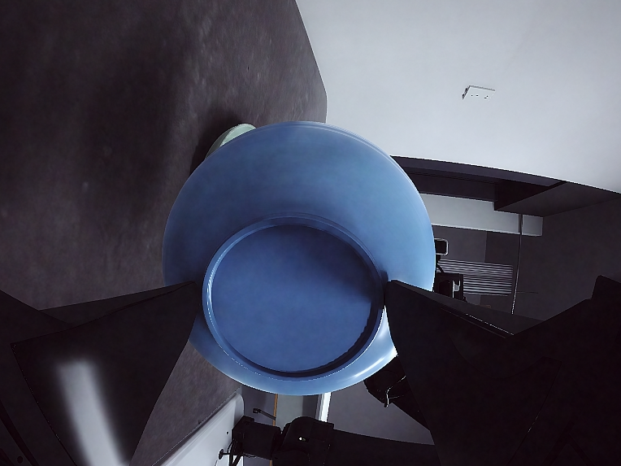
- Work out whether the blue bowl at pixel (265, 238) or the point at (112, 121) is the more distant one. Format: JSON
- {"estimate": "point at (112, 121)"}
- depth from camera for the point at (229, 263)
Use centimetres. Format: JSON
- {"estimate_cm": 9.5}
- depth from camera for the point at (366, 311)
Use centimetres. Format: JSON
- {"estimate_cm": 9.9}
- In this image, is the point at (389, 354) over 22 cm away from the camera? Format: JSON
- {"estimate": false}
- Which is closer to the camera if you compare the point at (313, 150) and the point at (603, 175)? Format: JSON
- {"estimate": "point at (313, 150)"}
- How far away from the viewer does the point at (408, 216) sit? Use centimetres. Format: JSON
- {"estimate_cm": 10.3}
